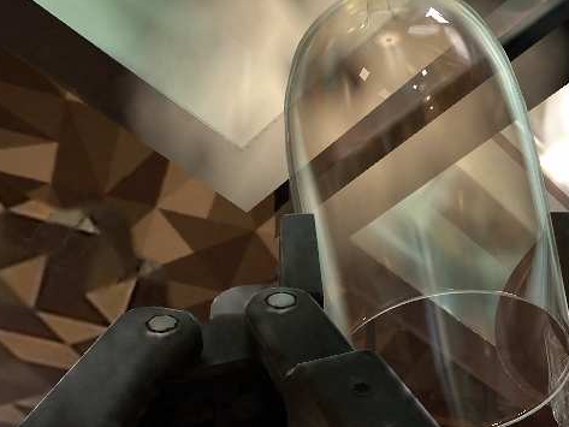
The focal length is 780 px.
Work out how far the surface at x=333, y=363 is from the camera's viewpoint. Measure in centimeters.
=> 10 cm
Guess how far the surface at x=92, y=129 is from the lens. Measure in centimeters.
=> 206 cm
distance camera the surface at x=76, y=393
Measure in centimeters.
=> 10 cm
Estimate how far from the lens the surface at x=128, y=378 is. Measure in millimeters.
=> 104 mm
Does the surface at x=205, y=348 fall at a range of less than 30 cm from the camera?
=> Yes
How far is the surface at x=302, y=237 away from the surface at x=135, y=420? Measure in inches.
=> 2 in
